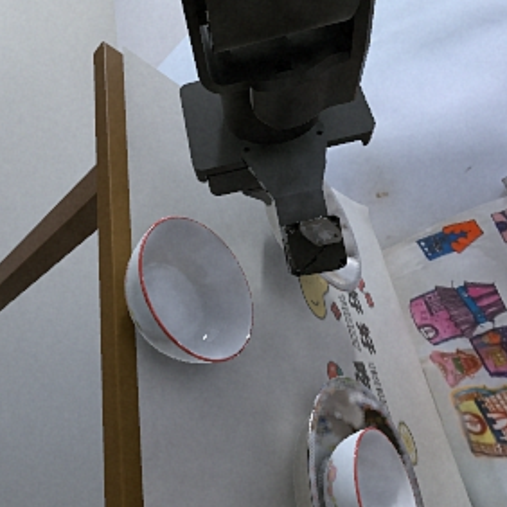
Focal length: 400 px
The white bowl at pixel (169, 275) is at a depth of 24.6 centimeters.
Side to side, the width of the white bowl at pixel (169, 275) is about 8.2 centimeters.
